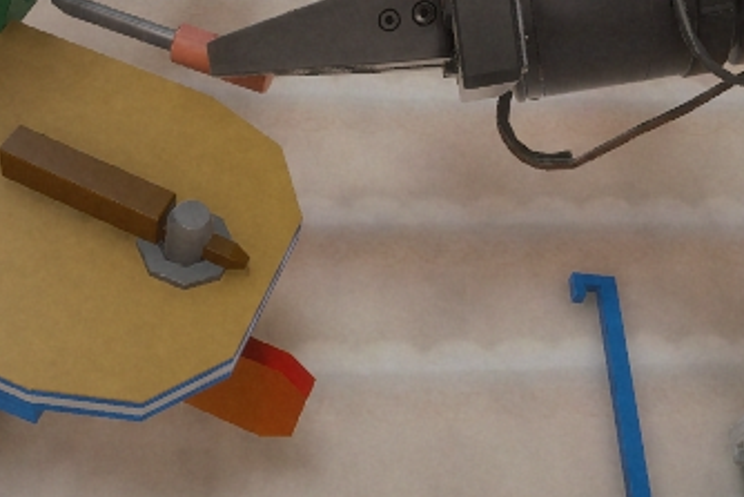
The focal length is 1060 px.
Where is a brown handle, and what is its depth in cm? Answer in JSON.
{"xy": [50, 157], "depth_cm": 29.6}
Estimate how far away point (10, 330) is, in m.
0.281
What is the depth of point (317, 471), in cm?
41.7
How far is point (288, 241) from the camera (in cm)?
30.9
